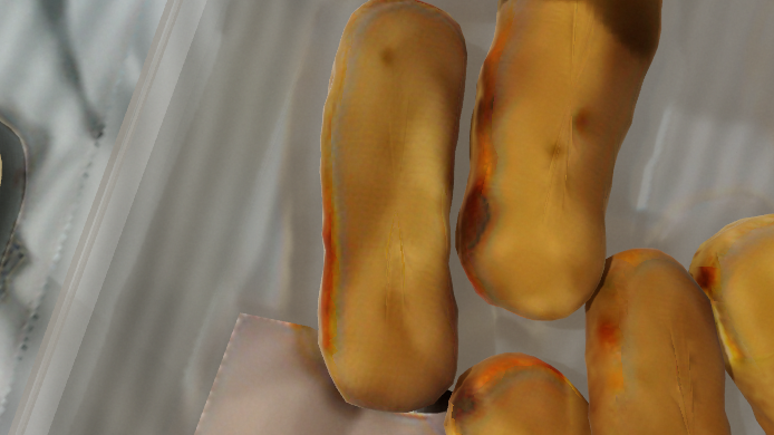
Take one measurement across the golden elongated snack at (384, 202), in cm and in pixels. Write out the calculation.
Real size: about 3.6 cm
Opposite edges: (322, 201), (451, 205)
Size in pixels = sqrt((451 - 322)^2 + (205 - 201)^2) = 129 px
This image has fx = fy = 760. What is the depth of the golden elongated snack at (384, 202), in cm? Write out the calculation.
Depth = focal length * real size / size in pixels = 760 * 3.6 / 129 = 21.2 cm
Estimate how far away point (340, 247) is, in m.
0.209
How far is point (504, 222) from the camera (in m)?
0.210
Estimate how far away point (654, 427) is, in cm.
20.2
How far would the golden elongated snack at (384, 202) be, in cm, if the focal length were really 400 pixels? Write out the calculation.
Depth = focal length * real size / size in pixels = 400 * 3.6 / 129 = 11.2 cm
